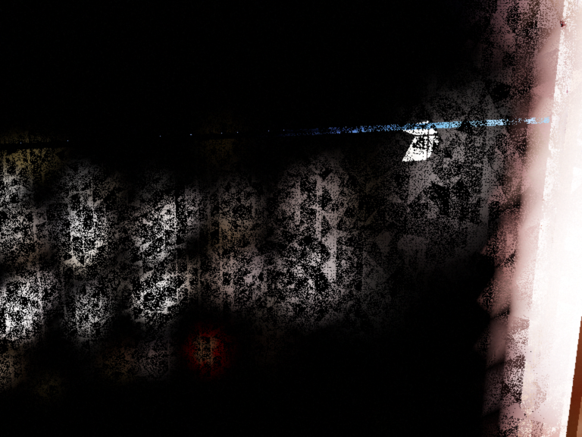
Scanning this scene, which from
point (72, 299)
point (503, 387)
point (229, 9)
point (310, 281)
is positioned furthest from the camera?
point (503, 387)

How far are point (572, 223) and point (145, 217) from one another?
1.215 metres

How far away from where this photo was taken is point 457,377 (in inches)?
119.54

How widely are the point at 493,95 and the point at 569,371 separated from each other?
952 mm

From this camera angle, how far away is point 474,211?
284.8cm

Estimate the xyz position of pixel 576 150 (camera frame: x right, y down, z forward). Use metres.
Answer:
(0.794, -0.189, 2.847)

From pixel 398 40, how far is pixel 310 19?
240 mm

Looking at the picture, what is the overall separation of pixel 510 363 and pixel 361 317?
72.8cm

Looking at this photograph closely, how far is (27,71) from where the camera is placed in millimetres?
2455

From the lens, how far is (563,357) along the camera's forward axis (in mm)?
3092

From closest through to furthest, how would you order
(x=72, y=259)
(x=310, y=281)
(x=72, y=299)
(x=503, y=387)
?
(x=72, y=299), (x=72, y=259), (x=310, y=281), (x=503, y=387)

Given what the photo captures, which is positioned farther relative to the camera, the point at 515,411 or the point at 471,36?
the point at 515,411

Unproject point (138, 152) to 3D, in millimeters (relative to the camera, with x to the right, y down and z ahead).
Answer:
(-386, -167, 2584)

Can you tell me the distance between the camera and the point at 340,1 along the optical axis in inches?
110.51

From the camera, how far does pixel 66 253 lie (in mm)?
2640

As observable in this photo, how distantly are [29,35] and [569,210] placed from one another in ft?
5.086

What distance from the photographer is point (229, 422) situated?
2926mm

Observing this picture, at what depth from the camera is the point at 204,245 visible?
2.713 metres

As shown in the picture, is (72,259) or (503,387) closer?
(72,259)

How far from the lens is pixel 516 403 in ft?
10.227

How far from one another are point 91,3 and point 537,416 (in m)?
1.817

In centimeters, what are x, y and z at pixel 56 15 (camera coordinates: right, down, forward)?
(-61.0, -52.7, 266.1)
